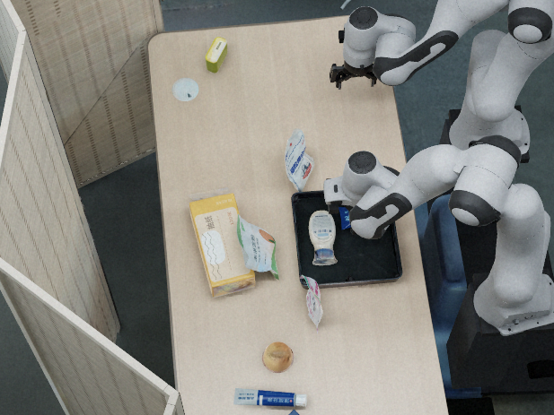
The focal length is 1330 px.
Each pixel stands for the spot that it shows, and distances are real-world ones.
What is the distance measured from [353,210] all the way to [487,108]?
43.5 centimetres

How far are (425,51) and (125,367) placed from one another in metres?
1.228

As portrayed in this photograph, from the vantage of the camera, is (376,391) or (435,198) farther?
(435,198)

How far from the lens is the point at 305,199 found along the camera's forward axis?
366.9 centimetres

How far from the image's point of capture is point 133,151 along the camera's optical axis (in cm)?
445.6

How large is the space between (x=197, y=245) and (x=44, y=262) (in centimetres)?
65.3

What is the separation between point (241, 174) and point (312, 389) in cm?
64.8

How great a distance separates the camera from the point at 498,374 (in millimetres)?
3888

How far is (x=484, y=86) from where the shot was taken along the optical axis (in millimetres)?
3364

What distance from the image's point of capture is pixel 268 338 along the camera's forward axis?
11.507ft

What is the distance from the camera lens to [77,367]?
110.86 inches

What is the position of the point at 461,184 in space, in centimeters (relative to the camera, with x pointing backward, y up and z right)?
(-294.6, 5.2, 40.9)

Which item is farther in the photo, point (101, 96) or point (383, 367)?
point (101, 96)

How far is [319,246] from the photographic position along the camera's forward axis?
356.9cm

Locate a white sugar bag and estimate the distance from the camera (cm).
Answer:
(298, 164), 361.7 cm

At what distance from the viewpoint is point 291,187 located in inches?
145.30

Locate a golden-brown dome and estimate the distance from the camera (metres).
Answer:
[274,356], 3.429 metres

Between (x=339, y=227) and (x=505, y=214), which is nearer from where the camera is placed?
(x=505, y=214)

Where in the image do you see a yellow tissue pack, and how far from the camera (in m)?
(224, 247), 3.529 m

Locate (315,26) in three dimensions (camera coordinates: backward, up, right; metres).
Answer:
(-3.910, 0.531, 0.113)

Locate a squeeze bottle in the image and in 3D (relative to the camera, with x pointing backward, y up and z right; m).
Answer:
(324, 221), at (-3.595, -0.039, 0.128)
